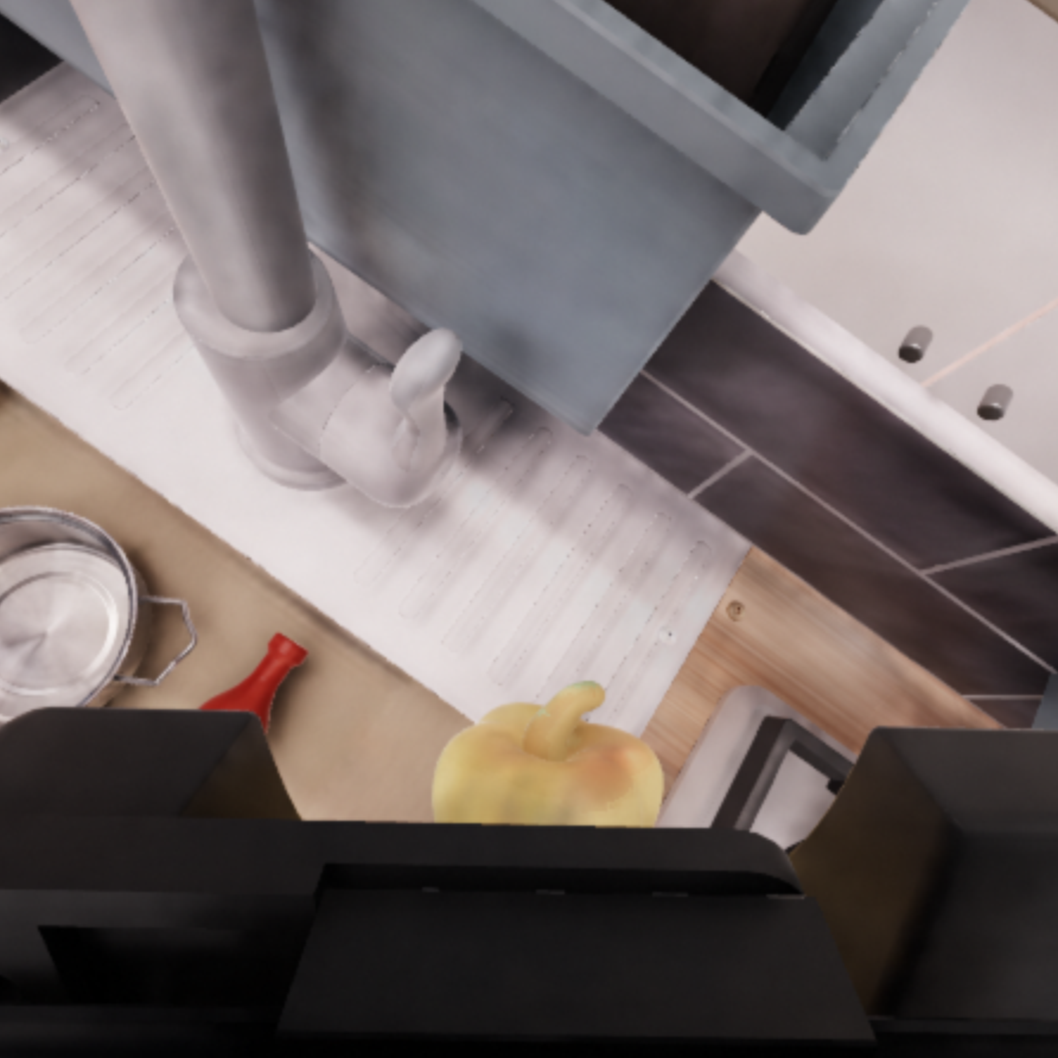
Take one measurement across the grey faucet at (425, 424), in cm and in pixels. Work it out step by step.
Physical size ≈ 3.2 cm
Edges: (362, 377), (460, 450)
Apparent size = sqrt((460 - 362)^2 + (450 - 377)^2) = 122 px
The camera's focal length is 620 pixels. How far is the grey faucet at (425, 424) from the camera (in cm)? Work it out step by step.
Depth = focal length * physical size / apparent size = 620 * 3.2 / 122 = 16.3 cm
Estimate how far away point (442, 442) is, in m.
0.165
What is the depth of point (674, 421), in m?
0.204
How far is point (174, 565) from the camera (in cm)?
29.1
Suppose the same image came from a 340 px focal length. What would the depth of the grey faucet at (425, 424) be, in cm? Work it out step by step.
Depth = focal length * physical size / apparent size = 340 * 3.2 / 122 = 8.9 cm
